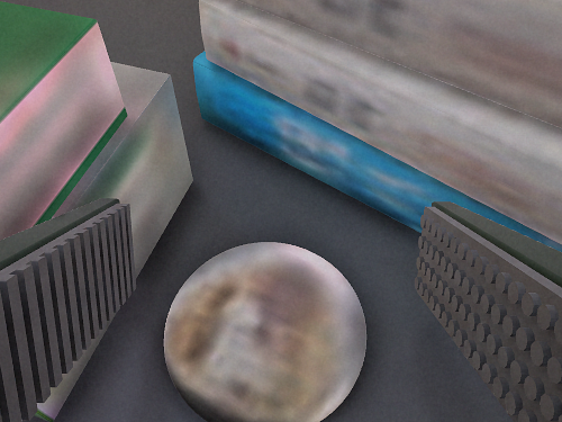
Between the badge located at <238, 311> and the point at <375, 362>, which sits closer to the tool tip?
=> The badge located at <238, 311>.
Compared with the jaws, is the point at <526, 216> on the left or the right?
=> Right.
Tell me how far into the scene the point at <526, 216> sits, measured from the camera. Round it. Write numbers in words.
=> Five inches.
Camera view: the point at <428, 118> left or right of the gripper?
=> Right.
